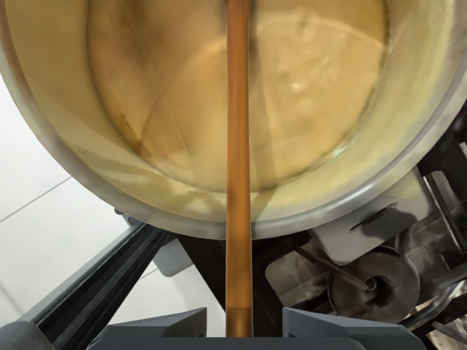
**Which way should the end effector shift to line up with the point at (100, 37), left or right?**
Left

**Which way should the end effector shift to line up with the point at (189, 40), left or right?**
Left

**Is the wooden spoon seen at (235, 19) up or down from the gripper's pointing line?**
Up

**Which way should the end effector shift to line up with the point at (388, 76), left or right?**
Right

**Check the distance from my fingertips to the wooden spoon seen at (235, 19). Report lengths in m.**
About 0.222 meters

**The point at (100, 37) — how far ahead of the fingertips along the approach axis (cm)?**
About 8.7 centimeters

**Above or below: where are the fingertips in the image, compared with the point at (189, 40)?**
Below

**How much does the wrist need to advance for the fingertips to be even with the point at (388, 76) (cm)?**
About 8.6 centimeters

